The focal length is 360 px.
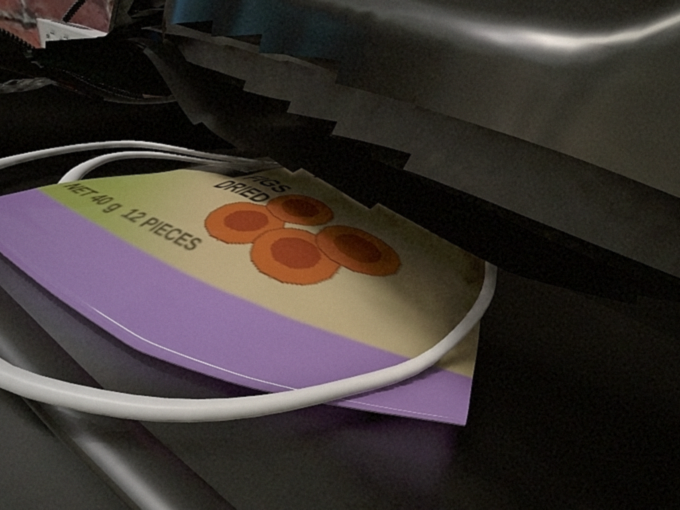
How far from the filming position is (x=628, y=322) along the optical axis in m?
0.163

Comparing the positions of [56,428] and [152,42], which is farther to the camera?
[152,42]

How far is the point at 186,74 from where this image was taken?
14.5 centimetres

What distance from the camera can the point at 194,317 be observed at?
8.9cm

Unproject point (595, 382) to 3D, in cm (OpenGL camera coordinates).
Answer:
(8.1, -4.0, -11.1)

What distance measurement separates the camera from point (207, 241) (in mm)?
108

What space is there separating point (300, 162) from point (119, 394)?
7.9 cm

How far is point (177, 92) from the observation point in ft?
0.454

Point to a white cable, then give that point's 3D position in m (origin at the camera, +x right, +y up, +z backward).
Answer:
(66,398), at (-0.045, -0.023, -0.061)

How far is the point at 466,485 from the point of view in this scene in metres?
0.072

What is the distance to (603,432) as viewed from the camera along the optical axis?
93mm

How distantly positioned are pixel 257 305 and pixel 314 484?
0.141 feet

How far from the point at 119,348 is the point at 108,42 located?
0.157 meters

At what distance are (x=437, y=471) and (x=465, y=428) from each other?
0.015 metres

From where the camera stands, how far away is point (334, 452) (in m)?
0.074

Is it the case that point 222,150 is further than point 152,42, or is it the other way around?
point 222,150

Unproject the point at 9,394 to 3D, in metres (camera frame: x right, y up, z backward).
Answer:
(-0.067, -0.028, -0.076)
